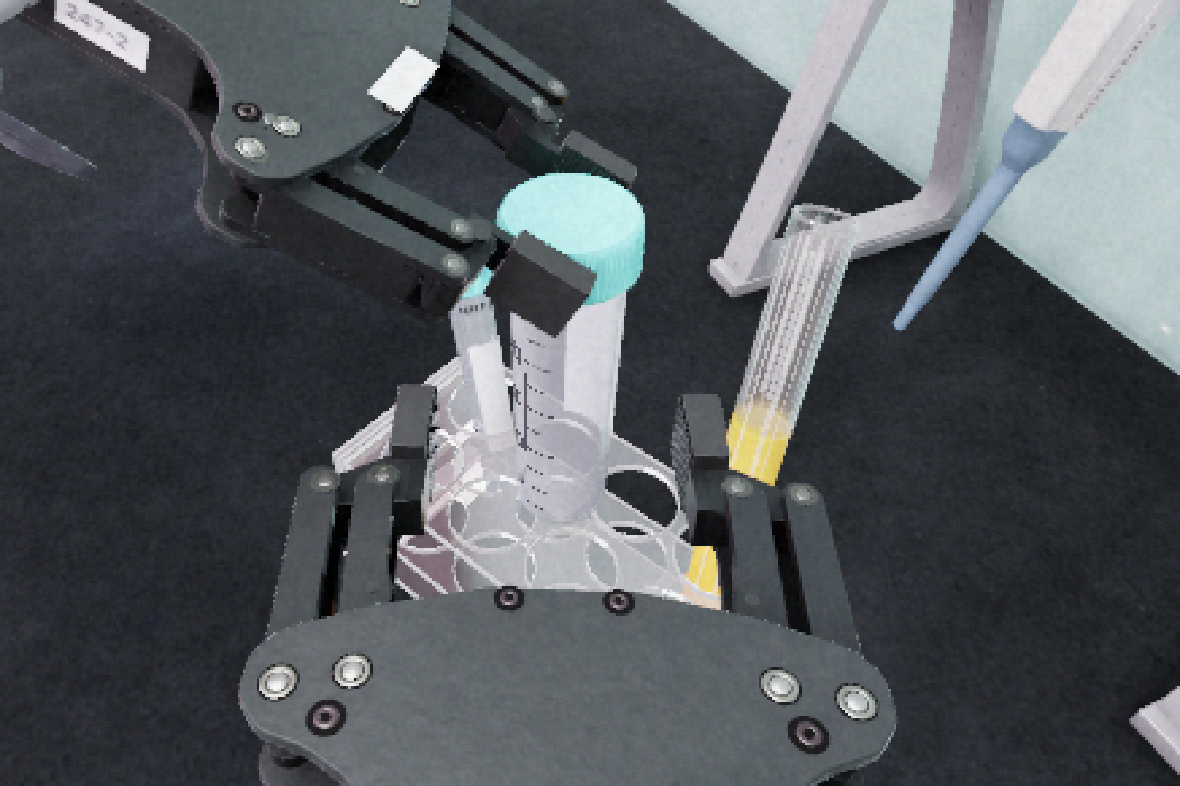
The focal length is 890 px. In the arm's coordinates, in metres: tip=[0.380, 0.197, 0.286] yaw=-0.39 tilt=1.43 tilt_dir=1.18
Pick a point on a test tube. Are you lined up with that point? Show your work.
Test tube: pixel (789, 344)
Where the gripper would land if lowered straight down: (541, 760)
Error right in the picture ≈ 0.068 m
Error up in the picture ≈ 0.058 m
Picture right, in the arm's axes = (cos(yaw), sin(yaw)) = (cos(-0.39), sin(-0.39)) = (0.925, -0.380)
Picture up, in the arm's axes = (-sin(yaw), cos(yaw)) = (0.380, 0.925)
Move = error right * picture right + error up * picture up = 0.068 * (0.925, -0.380) + 0.058 * (0.380, 0.925) = (0.085, 0.028) m
Target = tip + move = (0.380, 0.197) + (0.085, 0.028) = (0.465, 0.225) m
Distance to move = sqrt(0.085^2 + 0.028^2) = 0.089 m
Lined up (within 0.02 m)? 0.089 >= 0.02, so no
